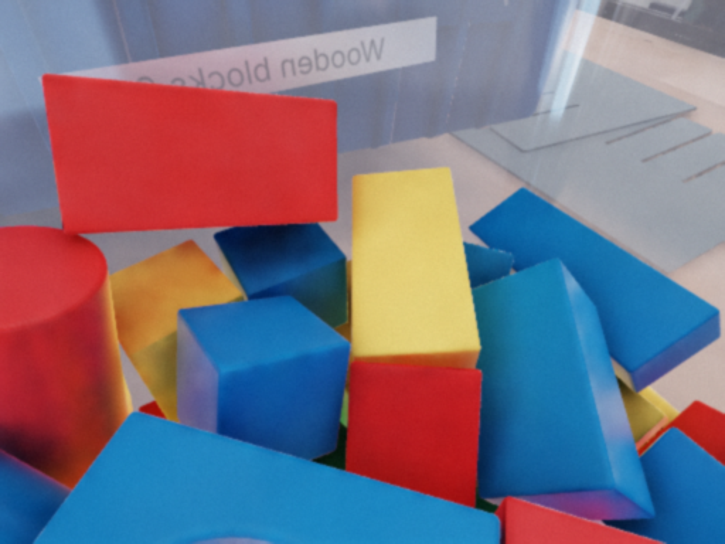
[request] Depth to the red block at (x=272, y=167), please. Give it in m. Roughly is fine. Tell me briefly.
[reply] About 0.09 meters.
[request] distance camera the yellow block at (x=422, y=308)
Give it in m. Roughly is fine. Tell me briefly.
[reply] The depth is 0.10 meters.
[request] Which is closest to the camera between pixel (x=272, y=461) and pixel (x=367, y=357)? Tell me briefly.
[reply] That would be pixel (x=272, y=461).
